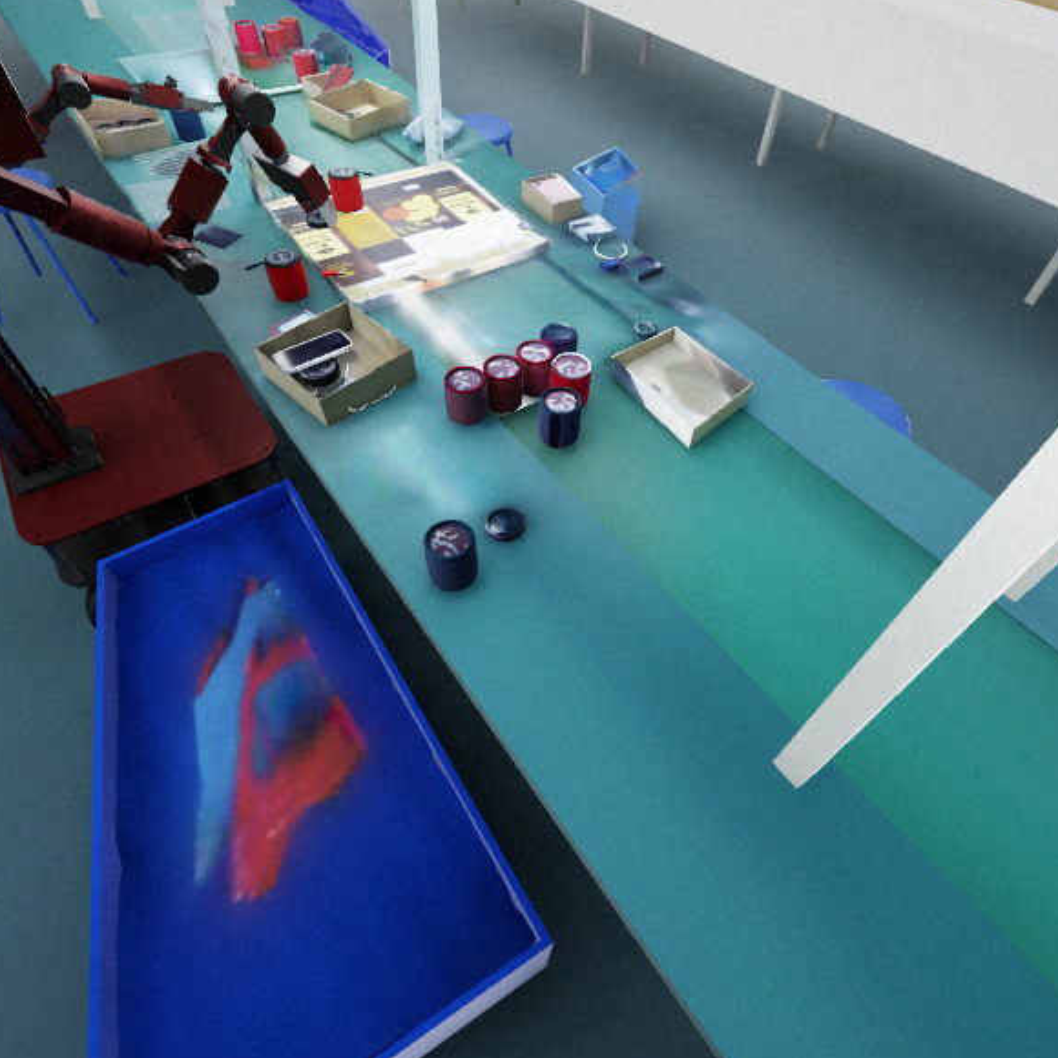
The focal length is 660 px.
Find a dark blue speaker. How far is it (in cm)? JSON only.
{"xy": [446, 539], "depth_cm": 96.0}
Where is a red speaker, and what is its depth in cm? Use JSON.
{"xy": [462, 396], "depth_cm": 117.4}
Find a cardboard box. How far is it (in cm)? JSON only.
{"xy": [369, 369], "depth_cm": 132.0}
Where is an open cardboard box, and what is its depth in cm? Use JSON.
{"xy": [356, 103], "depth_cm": 216.8}
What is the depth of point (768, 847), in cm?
79.8
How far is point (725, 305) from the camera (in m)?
2.914
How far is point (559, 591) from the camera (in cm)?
101.4
